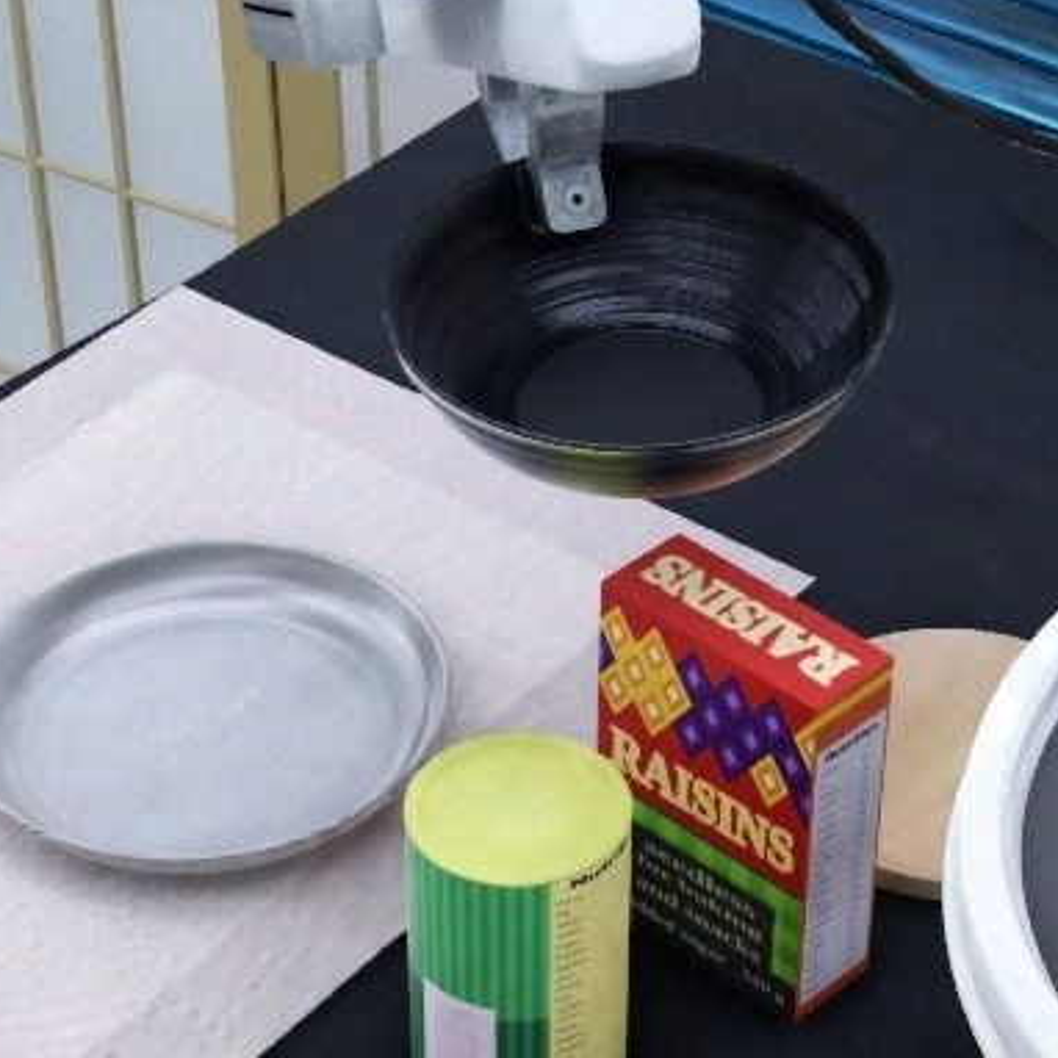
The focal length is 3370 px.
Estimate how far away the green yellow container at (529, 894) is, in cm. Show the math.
True span ≈ 6.2 cm
Edge pixels: (407, 894), (628, 894)
Span in pixels = 628 - 407 = 221 px
Depth = focal length * true span / span in pixels = 3370 * 6.2 / 221 = 94.5 cm
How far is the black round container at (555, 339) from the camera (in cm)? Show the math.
True span ≈ 13.8 cm
Edge pixels: (385, 319), (891, 319)
Span in pixels = 891 - 385 = 506 px
Depth = focal length * true span / span in pixels = 3370 * 13.8 / 506 = 91.9 cm
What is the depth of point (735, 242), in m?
0.97
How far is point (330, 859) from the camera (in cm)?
107.6
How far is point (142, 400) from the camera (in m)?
1.28
